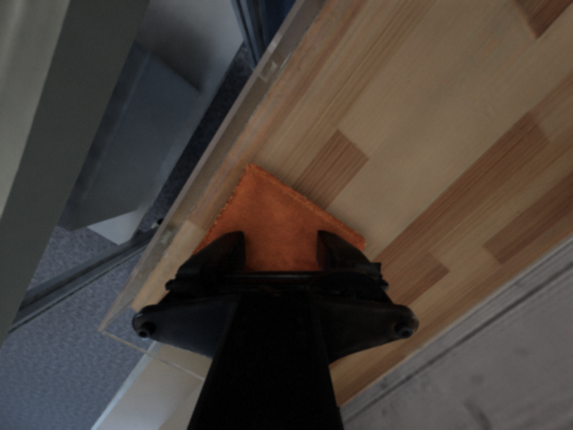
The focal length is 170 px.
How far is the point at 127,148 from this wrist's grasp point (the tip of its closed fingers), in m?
0.37

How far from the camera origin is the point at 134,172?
1.222 feet

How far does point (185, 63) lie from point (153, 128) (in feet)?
0.57

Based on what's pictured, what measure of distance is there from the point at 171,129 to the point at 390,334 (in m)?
0.49

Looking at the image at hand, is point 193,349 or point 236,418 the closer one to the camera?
point 236,418

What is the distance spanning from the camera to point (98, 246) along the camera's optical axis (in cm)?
71.5

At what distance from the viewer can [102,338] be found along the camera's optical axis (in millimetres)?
857

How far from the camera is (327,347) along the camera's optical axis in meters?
0.07

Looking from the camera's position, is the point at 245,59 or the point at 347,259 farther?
the point at 245,59

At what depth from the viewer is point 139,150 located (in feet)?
1.13

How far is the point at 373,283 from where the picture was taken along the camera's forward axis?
68 mm

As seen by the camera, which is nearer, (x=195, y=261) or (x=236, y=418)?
(x=236, y=418)

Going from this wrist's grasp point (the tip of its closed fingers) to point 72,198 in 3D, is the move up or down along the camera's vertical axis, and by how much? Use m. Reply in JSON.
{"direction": "up", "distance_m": 0.050}

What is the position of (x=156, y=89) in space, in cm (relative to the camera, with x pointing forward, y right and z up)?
(29.0, -21.8, 21.0)

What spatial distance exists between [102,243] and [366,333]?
1.02m

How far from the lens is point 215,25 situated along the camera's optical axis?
0.36 meters

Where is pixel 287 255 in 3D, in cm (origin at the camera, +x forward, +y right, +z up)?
(12.6, 0.1, -3.0)

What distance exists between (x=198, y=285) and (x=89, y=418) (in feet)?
6.26

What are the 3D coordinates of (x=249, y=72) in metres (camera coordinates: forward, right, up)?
(0.547, -0.117, 0.450)

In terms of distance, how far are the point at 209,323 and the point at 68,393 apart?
178.1 centimetres

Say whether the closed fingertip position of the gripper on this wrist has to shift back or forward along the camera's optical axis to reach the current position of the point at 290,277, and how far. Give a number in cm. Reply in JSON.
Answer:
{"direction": "back", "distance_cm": 3.9}

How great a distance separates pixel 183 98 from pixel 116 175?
0.20m

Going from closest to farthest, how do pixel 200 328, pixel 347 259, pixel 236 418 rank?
1. pixel 236 418
2. pixel 200 328
3. pixel 347 259

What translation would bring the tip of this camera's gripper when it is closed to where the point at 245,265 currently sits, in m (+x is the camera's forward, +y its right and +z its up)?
(0.007, -0.027, -0.018)

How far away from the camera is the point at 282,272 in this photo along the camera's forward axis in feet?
0.28

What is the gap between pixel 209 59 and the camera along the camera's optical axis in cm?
37.9

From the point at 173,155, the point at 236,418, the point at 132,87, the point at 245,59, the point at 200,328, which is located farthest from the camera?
the point at 245,59
